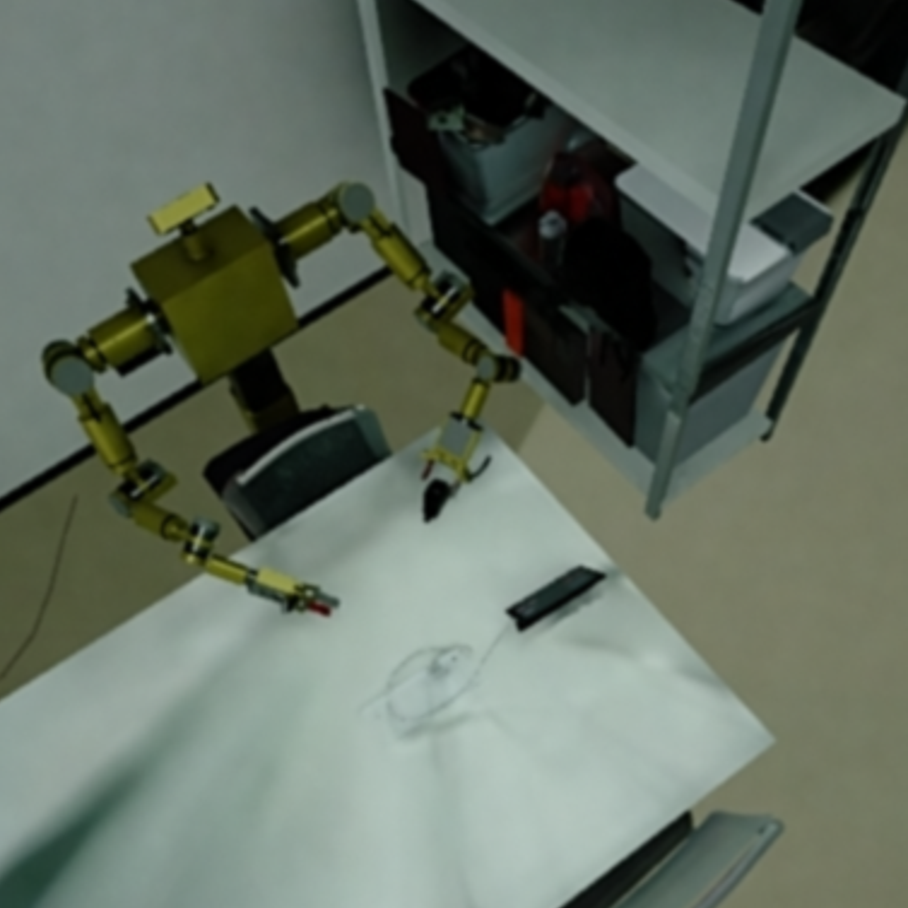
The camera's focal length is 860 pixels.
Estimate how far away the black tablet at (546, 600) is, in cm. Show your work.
Real span ≈ 22.9 cm
Edge pixels: (513, 621), (592, 571)
Apparent span = √((592 - 513)² + (621 - 571)²) = 93 px
Depth = focal length · real span / apparent span = 860 · 22.9 / 93 = 211.8 cm
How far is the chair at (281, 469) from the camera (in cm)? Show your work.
Real span ≈ 47.2 cm
Edge pixels: (224, 505), (374, 411)
Apparent span = √((374 - 224)² + (505 - 411)²) = 177 px
Depth = focal length · real span / apparent span = 860 · 47.2 / 177 = 229.3 cm
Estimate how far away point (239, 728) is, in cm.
207.9
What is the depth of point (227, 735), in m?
2.074
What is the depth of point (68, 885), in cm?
195.6
